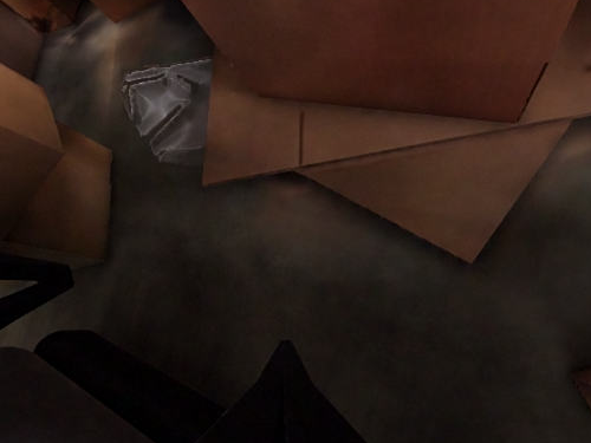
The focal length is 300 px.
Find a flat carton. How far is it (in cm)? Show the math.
Location: (434, 183)
Endpoints: (433, 145), (453, 255)
Size in pixels = √((453 − 433)² + (255 − 145)²) = 112 px
True size ≈ 9.7 cm
Depth = focal length × true size / size in pixels = 300 × 9.7 / 112 = 26.0 cm
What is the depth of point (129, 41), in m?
0.544
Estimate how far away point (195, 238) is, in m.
0.391
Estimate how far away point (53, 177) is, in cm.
40.3
